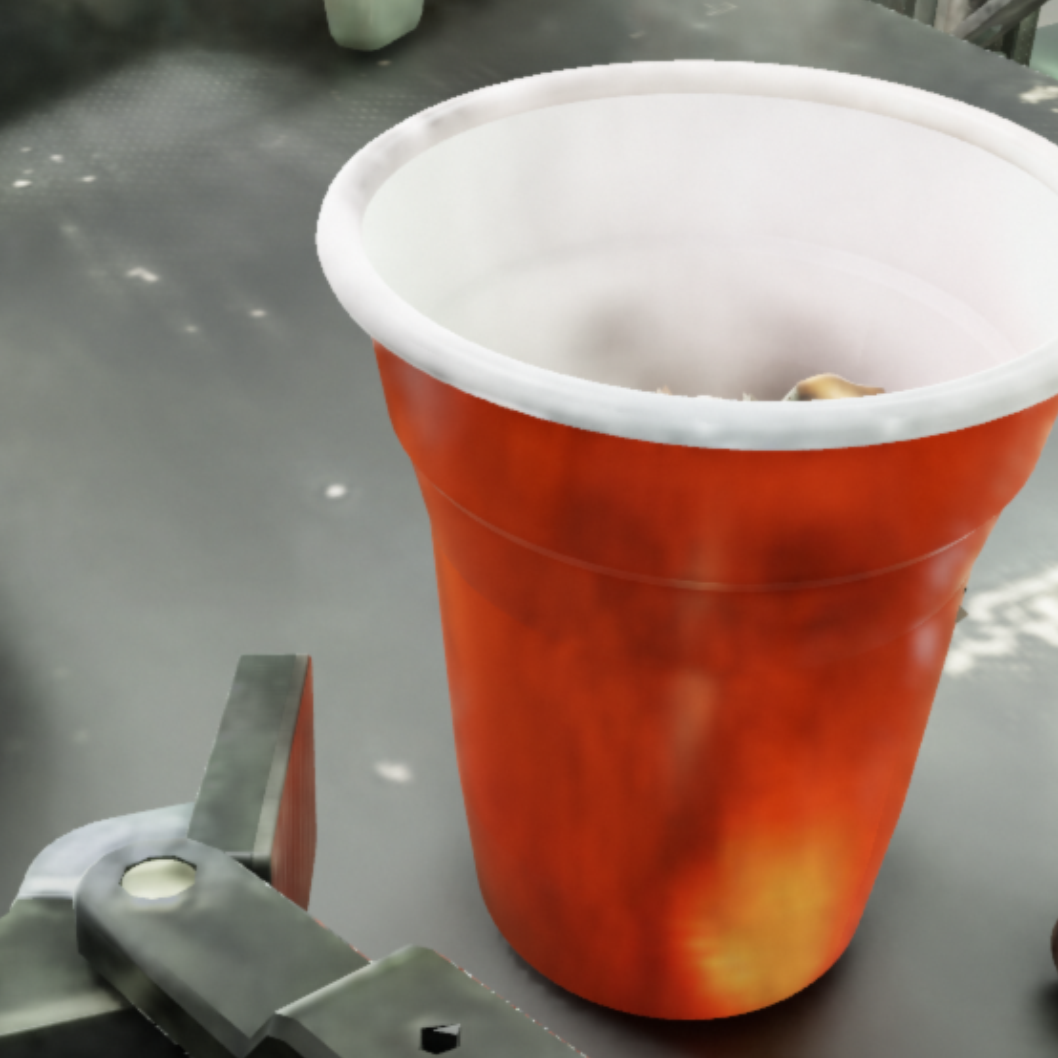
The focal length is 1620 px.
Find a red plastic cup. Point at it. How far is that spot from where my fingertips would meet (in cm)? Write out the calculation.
Where the fingertips would meet: pixel (728, 689), depth ≈ 17.1 cm
Red plastic cup: pixel (745, 591), depth ≈ 14.6 cm
Forward = object depth - fingertip depth = 14.6 - 17.1 = -2.5 cm
Right of the fingertips ≈ -0.2 cm
Down from the fingertips ≈ -1.2 cm
Total distance = √(forward² + right² + down²) = √((-2.5)² + (-0.2)² + (-1.2)²) = 2.8 cm
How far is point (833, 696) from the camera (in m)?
0.16
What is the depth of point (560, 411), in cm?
13.1
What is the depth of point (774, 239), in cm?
19.4
